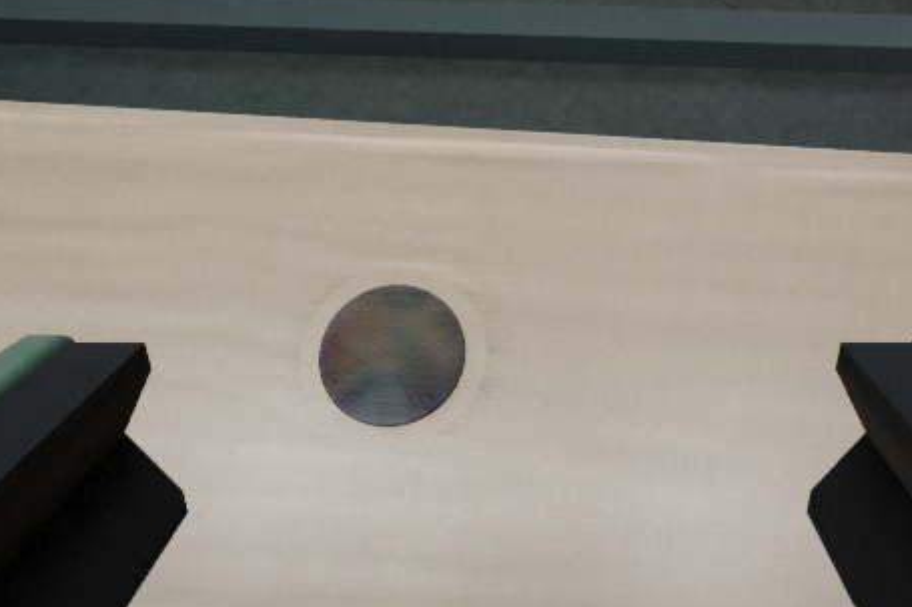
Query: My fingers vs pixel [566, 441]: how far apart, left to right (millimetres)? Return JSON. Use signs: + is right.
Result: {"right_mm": 14}
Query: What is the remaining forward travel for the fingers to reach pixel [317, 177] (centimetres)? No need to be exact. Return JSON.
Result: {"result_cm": 17}
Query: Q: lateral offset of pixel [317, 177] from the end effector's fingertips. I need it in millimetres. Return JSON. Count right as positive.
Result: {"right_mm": -72}
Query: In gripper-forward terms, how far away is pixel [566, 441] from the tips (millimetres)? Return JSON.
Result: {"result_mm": 107}
